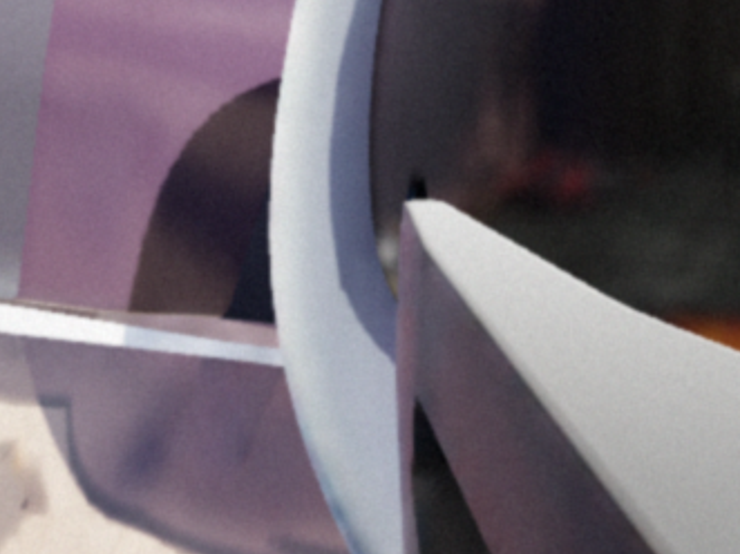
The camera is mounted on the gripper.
- Compute the norm of the vector from point (318, 521) to point (506, 119). In cm, please. Roughly is fine. Format: JSON
- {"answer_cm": 138}
- Which of point (97, 541) and point (271, 14) is at the front, depth-wise? Format: JSON
- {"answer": "point (271, 14)"}
- In the actual world, point (271, 14) is how far from point (316, 387)? In cm, please. Roughly is fine. Format: JSON
- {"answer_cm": 60}
- So which is further, point (506, 119) or point (251, 367)? Format: JSON
- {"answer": "point (251, 367)"}
- Give the depth of point (522, 1) relative to the camera. In cm, please. Roughly is fine. Format: JSON
- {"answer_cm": 23}
- Where along the depth axis is point (318, 521), counting from the camera? In cm, please. Roughly is fine. Format: JSON
- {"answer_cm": 158}
- how far away is point (316, 387) from the camera in this shot
In cm, please. Roughly is fine. Format: JSON
- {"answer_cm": 35}
